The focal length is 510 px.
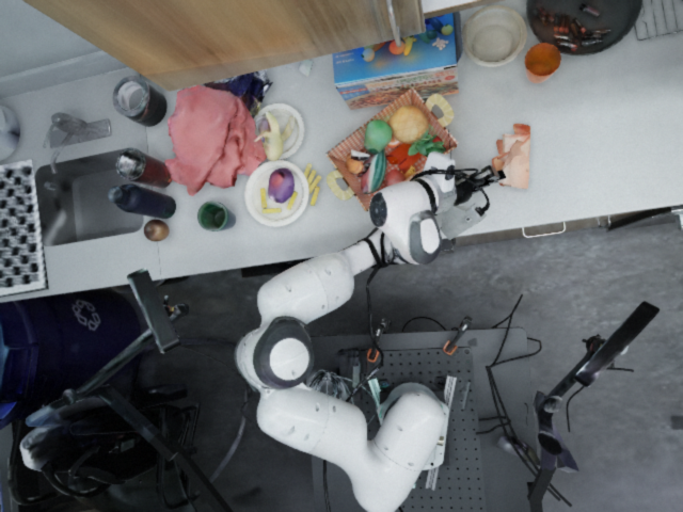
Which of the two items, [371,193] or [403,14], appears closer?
[403,14]

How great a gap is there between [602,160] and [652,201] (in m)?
0.14

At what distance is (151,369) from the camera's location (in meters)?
2.42

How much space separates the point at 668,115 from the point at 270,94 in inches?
38.60

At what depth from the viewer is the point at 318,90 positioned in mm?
1368

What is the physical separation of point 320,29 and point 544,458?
857mm

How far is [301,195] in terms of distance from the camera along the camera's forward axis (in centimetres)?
136.4

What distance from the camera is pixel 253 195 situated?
1.39 meters

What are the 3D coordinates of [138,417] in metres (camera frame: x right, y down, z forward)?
(-0.470, 0.374, 1.181)

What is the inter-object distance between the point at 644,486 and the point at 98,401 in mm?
1986

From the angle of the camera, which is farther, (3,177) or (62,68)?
(3,177)

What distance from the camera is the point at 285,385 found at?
33.10 inches

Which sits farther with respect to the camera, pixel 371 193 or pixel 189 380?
pixel 189 380

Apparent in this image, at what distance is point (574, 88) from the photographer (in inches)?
48.14

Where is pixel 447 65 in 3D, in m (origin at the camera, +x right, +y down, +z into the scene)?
(0.232, -0.417, 1.117)

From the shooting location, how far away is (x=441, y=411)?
98.8 cm

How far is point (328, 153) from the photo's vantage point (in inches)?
49.30
